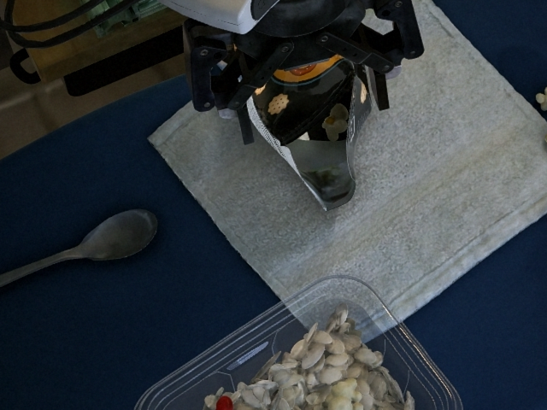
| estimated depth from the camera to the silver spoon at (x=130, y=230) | 1.27 meters |
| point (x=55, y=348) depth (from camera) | 1.23 meters |
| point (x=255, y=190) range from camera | 1.28 meters |
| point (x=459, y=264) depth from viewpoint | 1.24 meters |
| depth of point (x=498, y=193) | 1.27 meters |
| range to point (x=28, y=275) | 1.26 meters |
